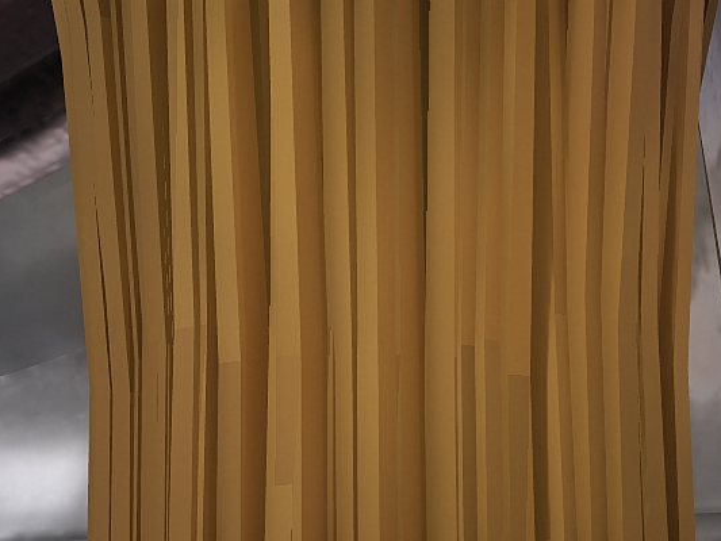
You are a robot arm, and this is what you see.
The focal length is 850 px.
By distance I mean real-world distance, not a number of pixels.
The estimated distance from the spot at pixel 192,77 to the spot at pixel 240,150 is 0.3 inches.
Along the camera's viewing axis, the spot at pixel 192,77 is 2.4 inches out.
As the crow flies, the spot at pixel 242,460 to the spot at pixel 636,131 is 1.4 inches.
The distance from the camera to the spot at pixel 636,131 is 2.4 inches.
Measured from the camera, the spot at pixel 242,460 is 2.2 inches away.
The depth of the spot at pixel 593,211 is 2.4 inches.
